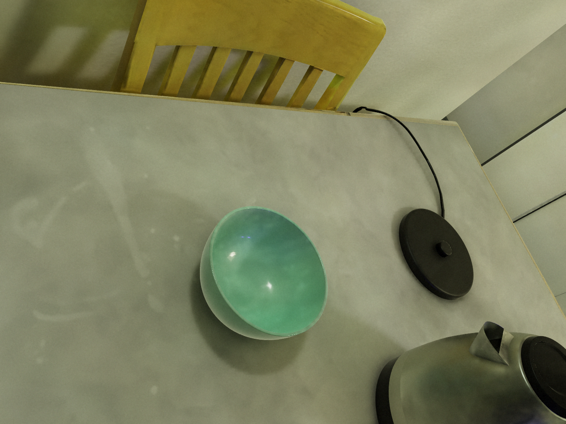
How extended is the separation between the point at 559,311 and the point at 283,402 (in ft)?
2.313

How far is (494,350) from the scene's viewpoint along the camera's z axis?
0.529 metres

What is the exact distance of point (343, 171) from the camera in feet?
2.711

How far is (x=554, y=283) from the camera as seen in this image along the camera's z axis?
90.05 inches

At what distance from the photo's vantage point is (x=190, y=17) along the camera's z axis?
0.654m

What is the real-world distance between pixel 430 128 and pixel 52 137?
2.504 feet

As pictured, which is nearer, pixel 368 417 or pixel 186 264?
pixel 186 264

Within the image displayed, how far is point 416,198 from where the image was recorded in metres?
0.913

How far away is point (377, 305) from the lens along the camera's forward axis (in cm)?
72.2

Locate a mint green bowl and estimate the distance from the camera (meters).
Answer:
[264, 298], 0.605 meters

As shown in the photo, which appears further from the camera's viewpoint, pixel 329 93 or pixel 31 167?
pixel 329 93

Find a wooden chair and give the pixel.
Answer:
(203,22)

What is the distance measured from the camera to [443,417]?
1.809 feet

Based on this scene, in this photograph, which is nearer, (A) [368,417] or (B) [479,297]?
(A) [368,417]

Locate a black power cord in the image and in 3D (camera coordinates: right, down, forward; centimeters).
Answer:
[427, 161], at (27.1, -9.5, 96.9)

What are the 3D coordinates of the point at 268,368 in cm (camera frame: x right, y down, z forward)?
(-1.6, 17.2, 57.1)

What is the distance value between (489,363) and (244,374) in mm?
256

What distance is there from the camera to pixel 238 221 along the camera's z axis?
58.3 cm

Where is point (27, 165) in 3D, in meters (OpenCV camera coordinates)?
(-0.258, -0.047, 0.523)

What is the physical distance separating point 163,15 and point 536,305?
82.3 cm
